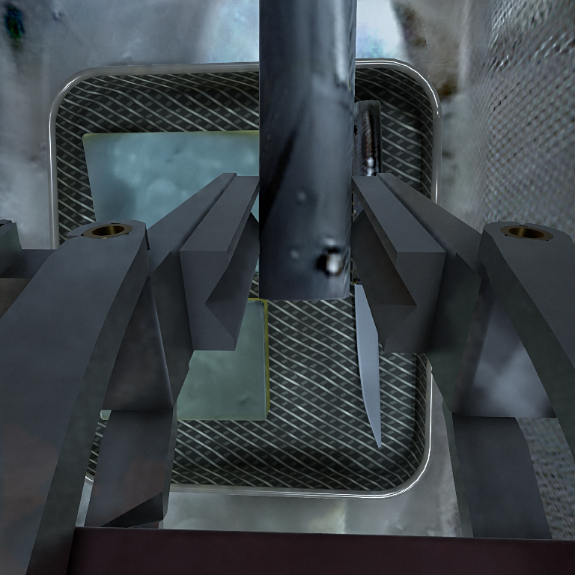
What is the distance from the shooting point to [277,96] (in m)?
0.103

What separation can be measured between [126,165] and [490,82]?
20.9cm

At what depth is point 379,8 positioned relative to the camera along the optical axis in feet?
0.766

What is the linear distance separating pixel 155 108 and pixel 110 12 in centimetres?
6.6

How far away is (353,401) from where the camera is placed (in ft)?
0.814

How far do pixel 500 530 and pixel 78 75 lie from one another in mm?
268

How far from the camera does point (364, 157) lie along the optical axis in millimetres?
225

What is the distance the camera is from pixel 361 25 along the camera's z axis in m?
0.235

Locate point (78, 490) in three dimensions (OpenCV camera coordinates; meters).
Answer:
(-0.011, 0.011, 0.021)

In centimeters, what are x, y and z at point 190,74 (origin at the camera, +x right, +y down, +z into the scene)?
(-5.6, -12.3, 22.2)

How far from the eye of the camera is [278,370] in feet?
0.820

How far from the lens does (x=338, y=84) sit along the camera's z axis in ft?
0.345

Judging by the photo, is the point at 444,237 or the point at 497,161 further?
the point at 497,161

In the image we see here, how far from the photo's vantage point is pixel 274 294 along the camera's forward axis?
0.109 m

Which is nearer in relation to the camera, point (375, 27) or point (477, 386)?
point (477, 386)

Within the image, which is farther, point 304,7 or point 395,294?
point 304,7

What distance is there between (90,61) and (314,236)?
9.17 inches
